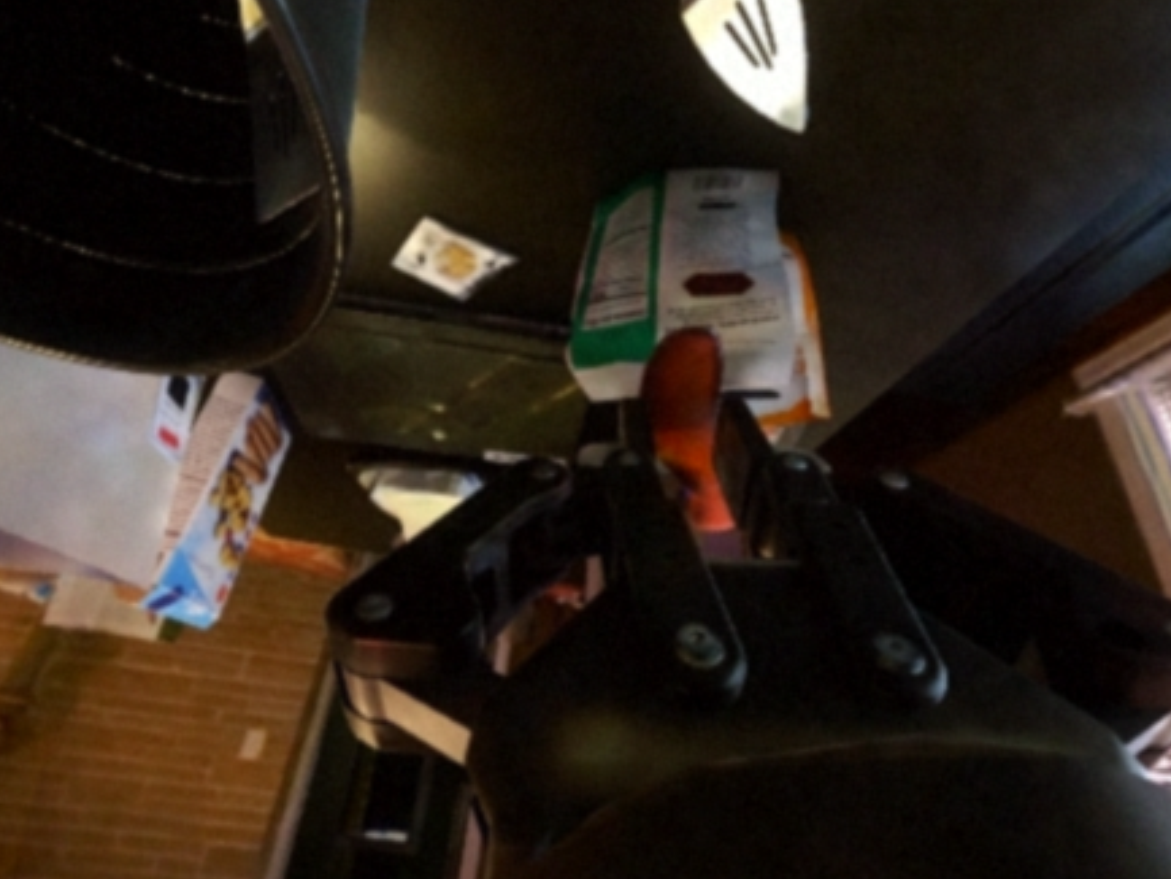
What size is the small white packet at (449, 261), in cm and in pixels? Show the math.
Physical span ≈ 8.3 cm
Edge pixels: (406, 241), (489, 279)
Span in pixels = √((489 - 406)² + (279 - 241)²) = 91 px
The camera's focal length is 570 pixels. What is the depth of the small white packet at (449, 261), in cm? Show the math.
Depth = focal length × physical span / span in pixels = 570 × 8.3 / 91 = 52.0 cm
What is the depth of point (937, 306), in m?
0.534
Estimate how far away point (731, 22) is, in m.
0.344
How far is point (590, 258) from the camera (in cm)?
43.2
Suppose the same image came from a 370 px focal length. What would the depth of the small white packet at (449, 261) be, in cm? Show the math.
Depth = focal length × physical span / span in pixels = 370 × 8.3 / 91 = 33.7 cm
